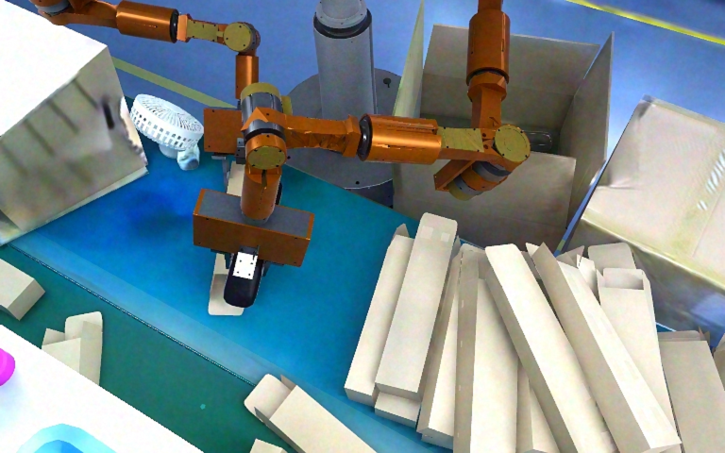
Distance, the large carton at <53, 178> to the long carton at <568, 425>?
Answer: 100.4 cm.
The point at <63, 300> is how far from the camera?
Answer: 104.8 cm.
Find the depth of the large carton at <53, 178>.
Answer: 108.7 cm.
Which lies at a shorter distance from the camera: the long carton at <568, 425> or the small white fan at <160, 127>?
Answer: The long carton.
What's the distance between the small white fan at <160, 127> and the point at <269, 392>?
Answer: 57.9 cm.
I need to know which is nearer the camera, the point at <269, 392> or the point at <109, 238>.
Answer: The point at <269, 392>.
